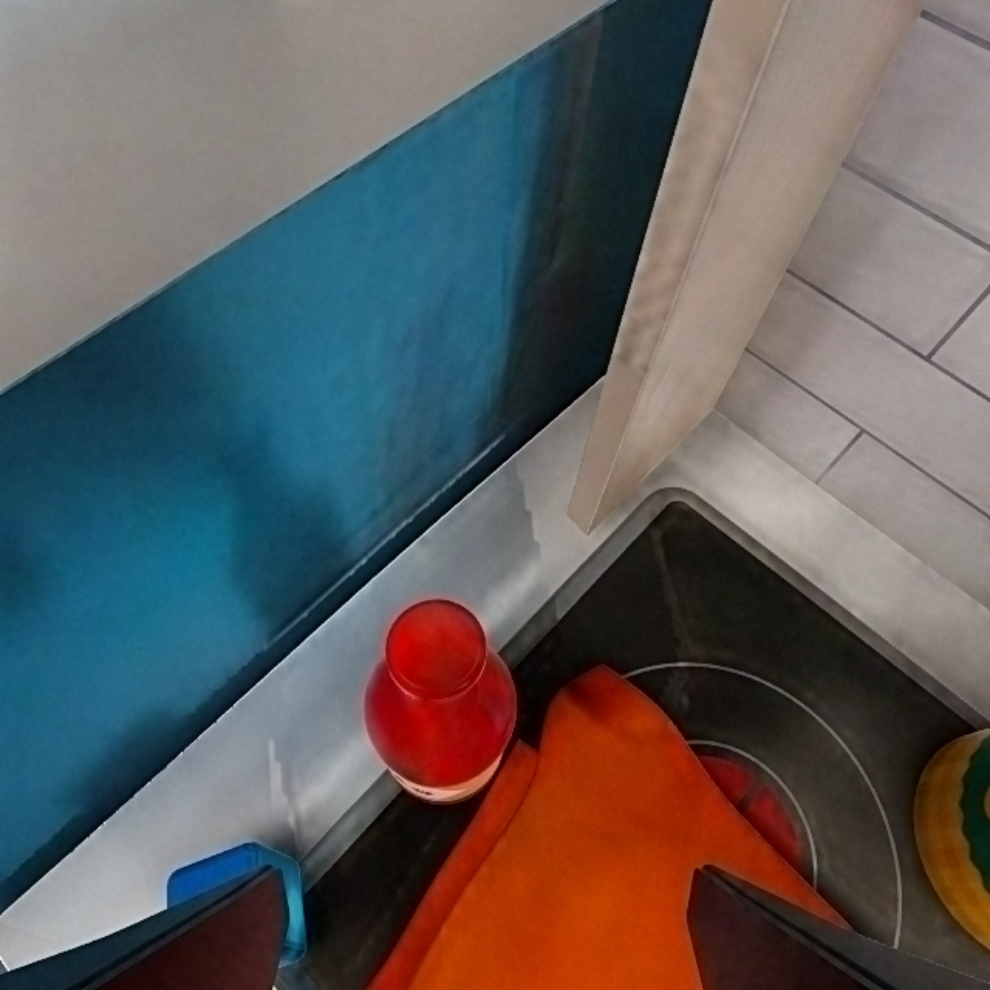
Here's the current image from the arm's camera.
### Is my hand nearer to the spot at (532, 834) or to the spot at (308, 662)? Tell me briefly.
Closer one's the spot at (532, 834).

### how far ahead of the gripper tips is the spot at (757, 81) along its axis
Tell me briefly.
Roughly 5.4cm ahead of the tips.

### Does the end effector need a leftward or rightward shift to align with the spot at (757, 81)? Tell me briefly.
Easy: right.

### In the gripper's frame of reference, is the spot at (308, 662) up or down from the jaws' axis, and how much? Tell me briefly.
The gripper should go 5.0cm down.

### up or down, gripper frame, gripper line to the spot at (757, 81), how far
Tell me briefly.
Jog 10.5cm up.

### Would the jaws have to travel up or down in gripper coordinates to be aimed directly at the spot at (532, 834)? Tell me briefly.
You'd move down.

